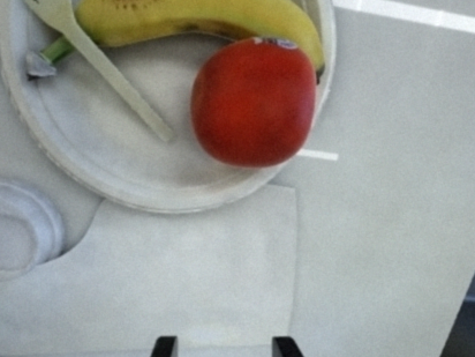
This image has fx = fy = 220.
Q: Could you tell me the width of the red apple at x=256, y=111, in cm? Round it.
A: The red apple at x=256, y=111: about 7 centimeters.
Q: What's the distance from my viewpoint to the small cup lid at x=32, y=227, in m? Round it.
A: Somewhere near 0.17 meters.
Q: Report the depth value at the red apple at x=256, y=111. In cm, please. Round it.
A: Looks like 11 centimeters.
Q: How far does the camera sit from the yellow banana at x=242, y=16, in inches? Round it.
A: Maybe 5 inches.
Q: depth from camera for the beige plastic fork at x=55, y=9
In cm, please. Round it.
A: 14 centimeters or so.
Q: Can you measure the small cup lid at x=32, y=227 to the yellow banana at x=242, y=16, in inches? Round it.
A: Around 8 inches.
